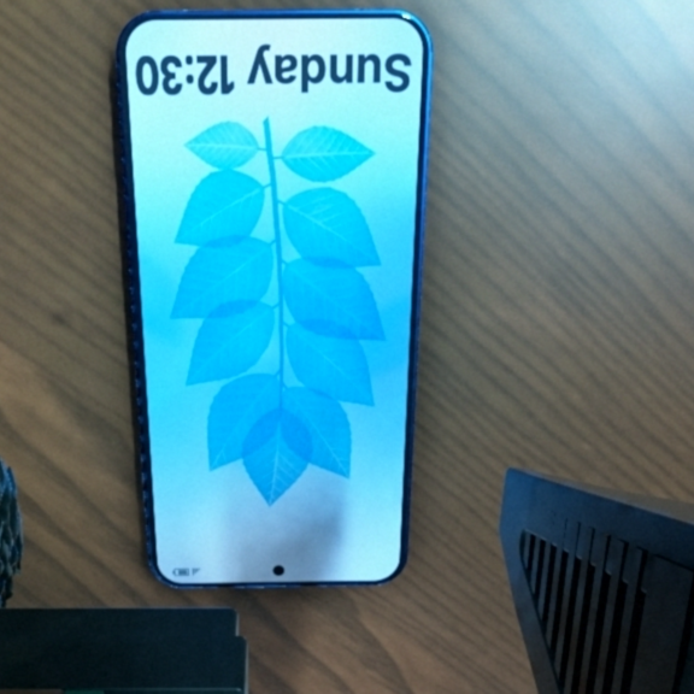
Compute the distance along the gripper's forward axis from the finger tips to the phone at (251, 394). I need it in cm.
About 6.6 centimetres.
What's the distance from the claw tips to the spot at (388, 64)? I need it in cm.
approx 11.1 centimetres
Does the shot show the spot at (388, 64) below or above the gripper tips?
In the shot, the spot at (388, 64) is above the gripper tips.
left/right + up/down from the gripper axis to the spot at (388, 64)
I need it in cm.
You'd move 3.1 centimetres right and 8.4 centimetres up.
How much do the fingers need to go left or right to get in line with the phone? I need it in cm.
Close to 0.3 centimetres left.
